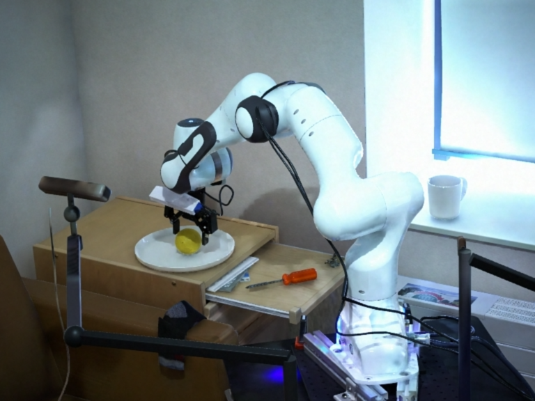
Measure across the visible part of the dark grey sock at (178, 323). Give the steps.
Physical size ≈ 6.9 cm
Edges: (166, 311), (186, 331)
Size in pixels = √((186 − 166)² + (331 − 311)²) = 28 px
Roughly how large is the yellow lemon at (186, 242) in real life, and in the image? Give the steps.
Physical size ≈ 6.9 cm
Edges: (179, 250), (197, 231)
Size in pixels = √((197 − 179)² + (250 − 231)²) = 26 px
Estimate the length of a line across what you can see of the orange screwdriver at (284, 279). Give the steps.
Physical size ≈ 19.0 cm
Edges: (245, 288), (316, 273)
Size in pixels = √((316 − 245)² + (288 − 273)²) = 73 px
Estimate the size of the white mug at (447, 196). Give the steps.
Physical size ≈ 12.6 cm
Edges: (447, 174), (447, 219)
Size in pixels = 219 − 174 = 45 px
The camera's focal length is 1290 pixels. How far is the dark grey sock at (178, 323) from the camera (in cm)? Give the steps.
Distance from the camera = focal length × physical size / size in pixels = 1290 × 6.9 / 28 = 317.9 cm
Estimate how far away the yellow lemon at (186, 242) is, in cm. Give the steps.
Distance from the camera = focal length × physical size / size in pixels = 1290 × 6.9 / 26 = 342.3 cm
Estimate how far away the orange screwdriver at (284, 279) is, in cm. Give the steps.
Distance from the camera = focal length × physical size / size in pixels = 1290 × 19.0 / 73 = 335.8 cm
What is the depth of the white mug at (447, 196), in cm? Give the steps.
Distance from the camera = focal length × physical size / size in pixels = 1290 × 12.6 / 45 = 361.2 cm
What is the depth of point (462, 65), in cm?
363.2
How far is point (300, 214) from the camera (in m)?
3.596
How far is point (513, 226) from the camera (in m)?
3.355
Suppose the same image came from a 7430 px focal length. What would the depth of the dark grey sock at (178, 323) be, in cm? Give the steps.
Distance from the camera = focal length × physical size / size in pixels = 7430 × 6.9 / 28 = 1831.0 cm
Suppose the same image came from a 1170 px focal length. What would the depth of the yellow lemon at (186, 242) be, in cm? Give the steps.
Distance from the camera = focal length × physical size / size in pixels = 1170 × 6.9 / 26 = 310.5 cm
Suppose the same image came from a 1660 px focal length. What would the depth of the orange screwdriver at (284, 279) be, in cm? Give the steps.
Distance from the camera = focal length × physical size / size in pixels = 1660 × 19.0 / 73 = 432.1 cm
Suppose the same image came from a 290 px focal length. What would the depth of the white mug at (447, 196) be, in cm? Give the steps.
Distance from the camera = focal length × physical size / size in pixels = 290 × 12.6 / 45 = 81.2 cm
